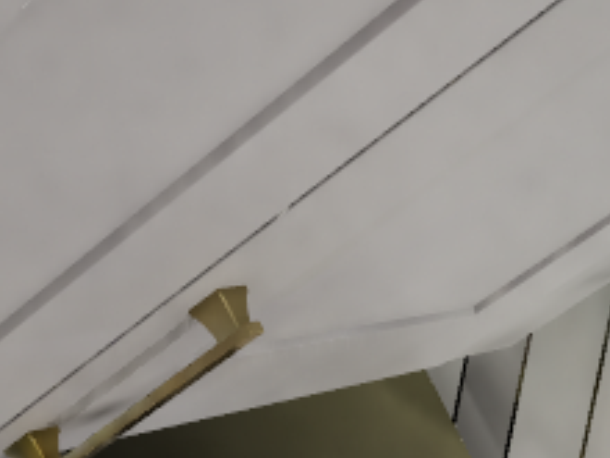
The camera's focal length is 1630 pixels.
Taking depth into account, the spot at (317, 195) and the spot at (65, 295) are 10.4 cm apart.
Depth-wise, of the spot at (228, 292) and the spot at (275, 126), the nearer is the spot at (275, 126).
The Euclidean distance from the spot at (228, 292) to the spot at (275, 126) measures 16.0 cm.
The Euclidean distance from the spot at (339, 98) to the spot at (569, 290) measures 59.1 cm.
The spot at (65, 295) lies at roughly 60.3 cm from the camera.
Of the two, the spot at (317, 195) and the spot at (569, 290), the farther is the spot at (569, 290).
